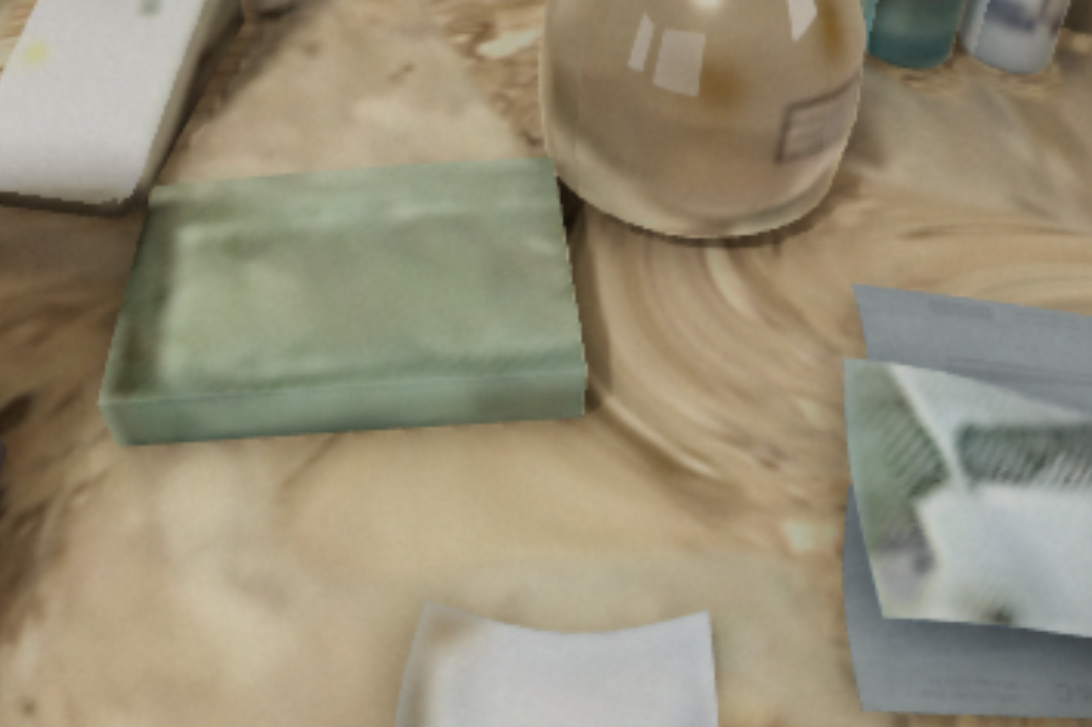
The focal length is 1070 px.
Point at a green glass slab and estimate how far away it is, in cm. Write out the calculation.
Location: (474, 261)
Edge pixels: (117, 314), (571, 286)
Span in pixels = sqrt((571 - 117)^2 + (314 - 286)^2) = 455 px
True span: about 11.1 cm
Distance = focal length * true span / span in pixels = 1070 * 11.1 / 455 = 26.1 cm
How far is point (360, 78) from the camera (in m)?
0.337
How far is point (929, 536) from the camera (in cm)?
21.3
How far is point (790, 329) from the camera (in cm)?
26.7
